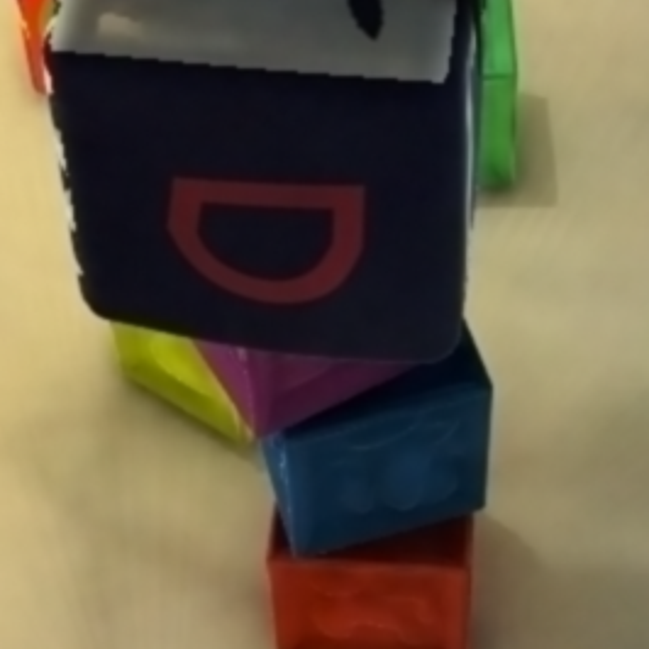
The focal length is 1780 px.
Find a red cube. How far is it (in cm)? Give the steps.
Pixel: (406, 598)
Edge pixels: (268, 578), (470, 593)
Span in pixels = √((470 − 268)² + (593 − 578)²) = 203 px
Real span ≈ 5.5 cm
Distance from the camera = focal length × real span / span in pixels = 1780 × 5.5 / 203 = 48.2 cm
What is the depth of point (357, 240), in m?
0.346
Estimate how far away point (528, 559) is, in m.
0.534
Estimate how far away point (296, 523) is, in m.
0.459
